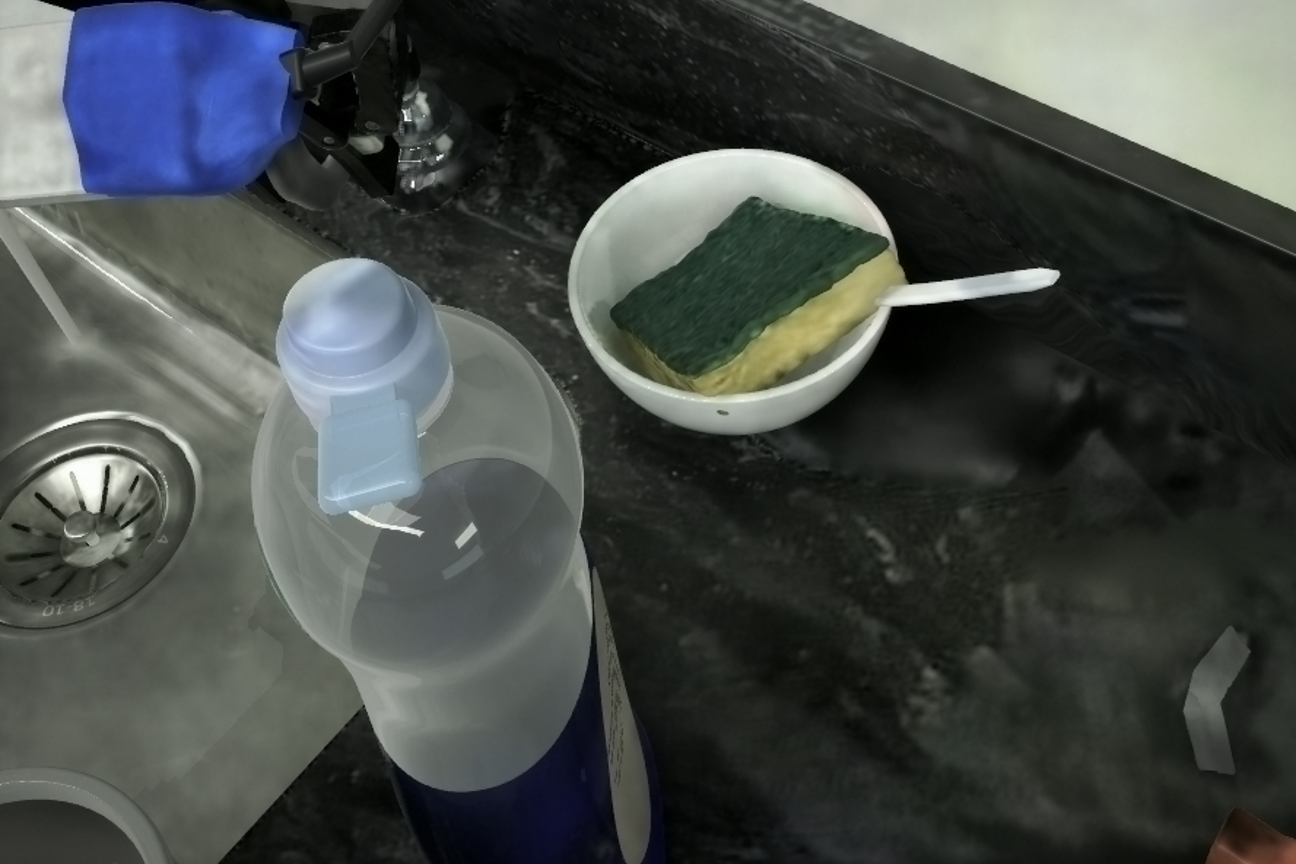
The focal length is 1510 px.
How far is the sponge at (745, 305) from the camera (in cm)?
54.6
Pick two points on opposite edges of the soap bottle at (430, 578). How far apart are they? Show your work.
Real size ≈ 5.9 cm
Opposite edges: (289, 612), (586, 541)
Size in pixels = √((586 - 289)² + (612 - 541)²) = 305 px
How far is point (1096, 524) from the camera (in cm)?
52.9
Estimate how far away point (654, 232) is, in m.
0.586
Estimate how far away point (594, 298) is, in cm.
55.9
